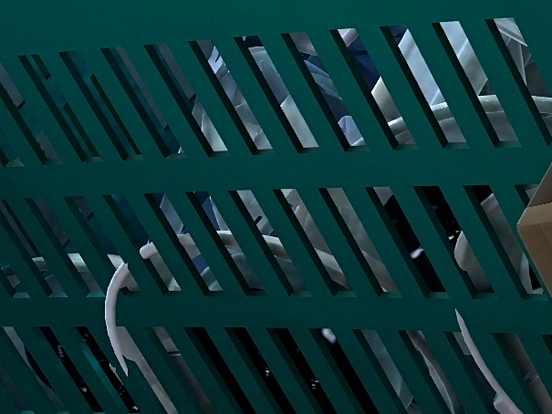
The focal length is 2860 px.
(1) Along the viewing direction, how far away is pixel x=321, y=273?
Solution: approx. 887 mm
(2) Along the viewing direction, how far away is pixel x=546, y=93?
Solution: approx. 1058 mm
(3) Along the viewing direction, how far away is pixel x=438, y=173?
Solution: approx. 819 mm
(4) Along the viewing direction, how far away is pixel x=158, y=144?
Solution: approx. 890 mm
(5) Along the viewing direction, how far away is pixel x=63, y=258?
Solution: approx. 965 mm
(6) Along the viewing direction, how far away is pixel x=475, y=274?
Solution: approx. 853 mm
